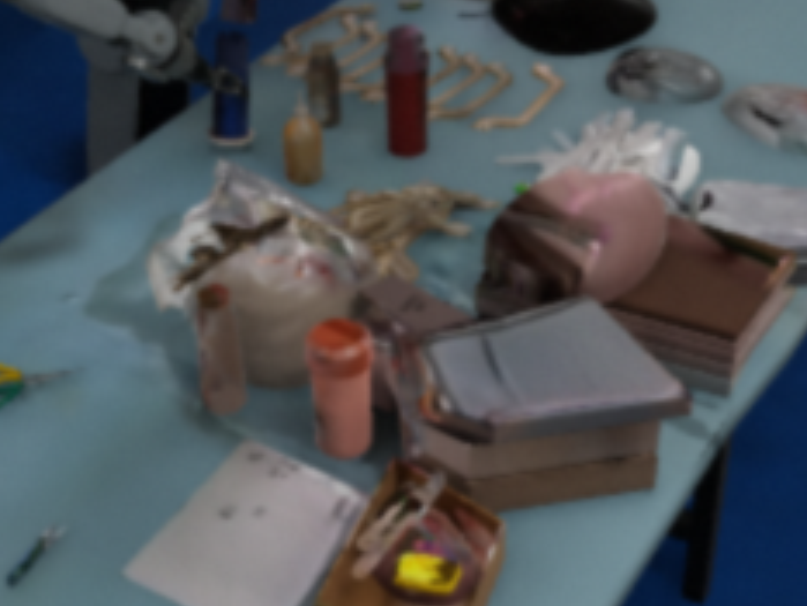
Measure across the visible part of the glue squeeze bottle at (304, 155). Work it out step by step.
Real span: about 12.5 cm
Edges: (304, 117), (304, 186)
Apparent span = 186 - 117 = 69 px
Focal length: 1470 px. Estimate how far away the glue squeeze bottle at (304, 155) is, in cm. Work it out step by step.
Depth = focal length * real span / apparent span = 1470 * 12.5 / 69 = 266.3 cm
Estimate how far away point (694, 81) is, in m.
2.754
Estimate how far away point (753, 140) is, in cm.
262.9
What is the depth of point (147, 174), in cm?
270.8
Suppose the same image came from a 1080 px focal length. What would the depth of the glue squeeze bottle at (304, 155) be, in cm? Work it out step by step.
Depth = focal length * real span / apparent span = 1080 * 12.5 / 69 = 195.7 cm
